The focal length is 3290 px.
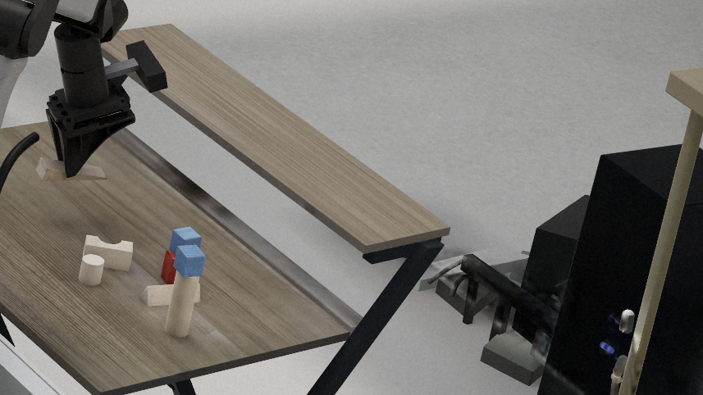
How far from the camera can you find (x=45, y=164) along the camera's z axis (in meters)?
4.326

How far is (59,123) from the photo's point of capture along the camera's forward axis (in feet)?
14.084

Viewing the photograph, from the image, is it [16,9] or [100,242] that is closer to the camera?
[16,9]

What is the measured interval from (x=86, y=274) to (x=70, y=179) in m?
0.176

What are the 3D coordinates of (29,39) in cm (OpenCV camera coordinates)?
(-38.6, -18.9, 393.6)

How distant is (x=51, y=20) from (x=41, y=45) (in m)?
0.033

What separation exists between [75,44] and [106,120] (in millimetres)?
124

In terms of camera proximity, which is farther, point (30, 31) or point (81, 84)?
point (81, 84)

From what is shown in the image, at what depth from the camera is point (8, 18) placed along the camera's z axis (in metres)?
3.941

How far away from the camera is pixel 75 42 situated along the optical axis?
4222 millimetres

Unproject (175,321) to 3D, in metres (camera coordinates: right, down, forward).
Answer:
(-0.222, 0.156, 4.138)

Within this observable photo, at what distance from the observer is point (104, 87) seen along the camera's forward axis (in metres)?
4.282

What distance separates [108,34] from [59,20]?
0.284ft

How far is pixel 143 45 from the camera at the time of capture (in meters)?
4.334

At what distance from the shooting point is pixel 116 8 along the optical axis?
4.293 m

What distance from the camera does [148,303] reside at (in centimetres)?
420.5

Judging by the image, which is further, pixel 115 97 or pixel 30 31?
pixel 115 97
